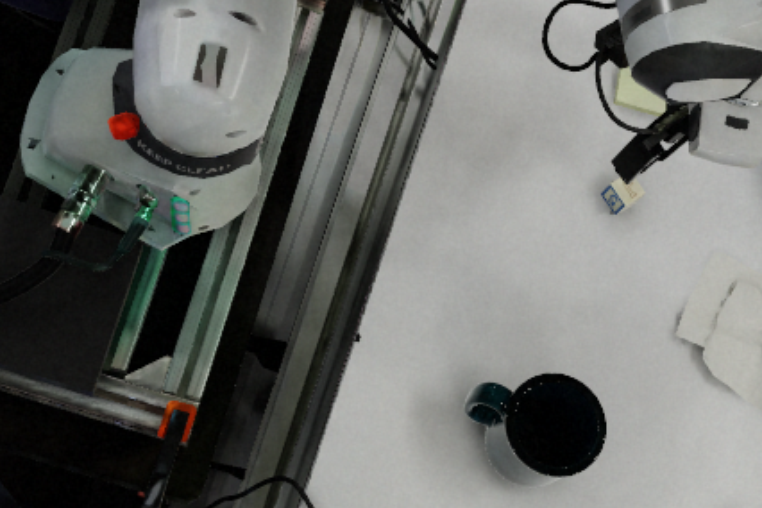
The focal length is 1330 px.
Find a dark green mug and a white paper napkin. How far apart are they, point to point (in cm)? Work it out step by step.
Dark green mug: at (528, 440), depth ≈ 136.8 cm
White paper napkin: at (745, 360), depth ≈ 144.8 cm
Gap in the image plane ≈ 25.8 cm
Depth gap = 144.8 − 136.8 = 8.0 cm
Straight-line distance = √(gap in the image plane² + depth gap²) = √(25.8² + 8.0²) = 27.0 cm
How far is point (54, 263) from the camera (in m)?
1.20
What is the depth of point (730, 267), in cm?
147.4
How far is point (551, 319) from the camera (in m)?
1.42
